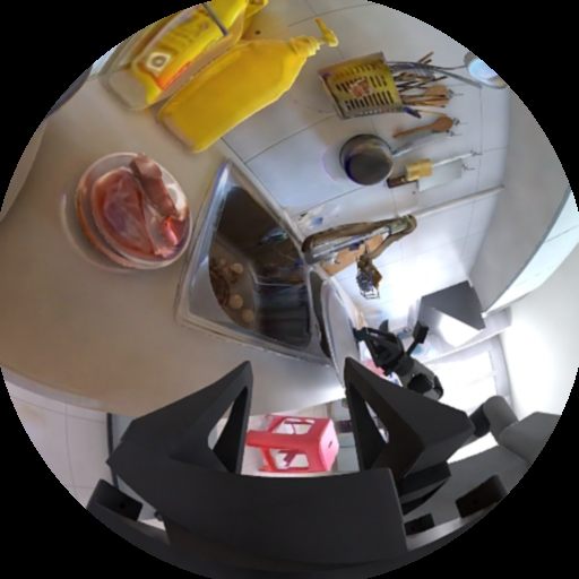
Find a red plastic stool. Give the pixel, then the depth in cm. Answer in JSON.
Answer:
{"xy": [325, 442], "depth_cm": 94.1}

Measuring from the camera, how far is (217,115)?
23.3 centimetres

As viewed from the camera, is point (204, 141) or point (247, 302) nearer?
point (204, 141)

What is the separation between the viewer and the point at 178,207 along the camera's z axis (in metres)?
0.224

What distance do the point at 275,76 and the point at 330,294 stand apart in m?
0.429

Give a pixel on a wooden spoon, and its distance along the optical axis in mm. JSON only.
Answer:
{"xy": [446, 126], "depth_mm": 327}

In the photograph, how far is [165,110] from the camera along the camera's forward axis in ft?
0.660

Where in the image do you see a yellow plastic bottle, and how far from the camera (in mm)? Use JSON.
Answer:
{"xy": [244, 89], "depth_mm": 201}

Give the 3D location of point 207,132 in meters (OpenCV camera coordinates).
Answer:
(-0.137, -0.262, 0.256)

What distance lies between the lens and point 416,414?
0.043 metres

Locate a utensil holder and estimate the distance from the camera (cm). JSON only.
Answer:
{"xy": [377, 92], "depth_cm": 24.1}

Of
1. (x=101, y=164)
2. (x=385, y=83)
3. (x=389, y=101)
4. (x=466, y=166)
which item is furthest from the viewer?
(x=466, y=166)

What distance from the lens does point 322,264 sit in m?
0.812

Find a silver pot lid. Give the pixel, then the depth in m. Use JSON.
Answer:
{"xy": [342, 321], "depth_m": 0.410}

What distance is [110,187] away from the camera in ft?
0.406

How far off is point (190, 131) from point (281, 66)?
0.592ft

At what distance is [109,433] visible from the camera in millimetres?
392

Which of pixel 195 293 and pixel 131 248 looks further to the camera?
pixel 195 293

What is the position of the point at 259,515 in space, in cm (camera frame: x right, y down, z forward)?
(-0.6, 4.4, 2.2)

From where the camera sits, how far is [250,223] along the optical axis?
0.548 meters

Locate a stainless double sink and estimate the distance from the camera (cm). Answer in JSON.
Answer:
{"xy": [284, 301], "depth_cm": 62.7}

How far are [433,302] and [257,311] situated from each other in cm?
133.0

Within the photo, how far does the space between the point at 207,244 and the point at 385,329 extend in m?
1.451
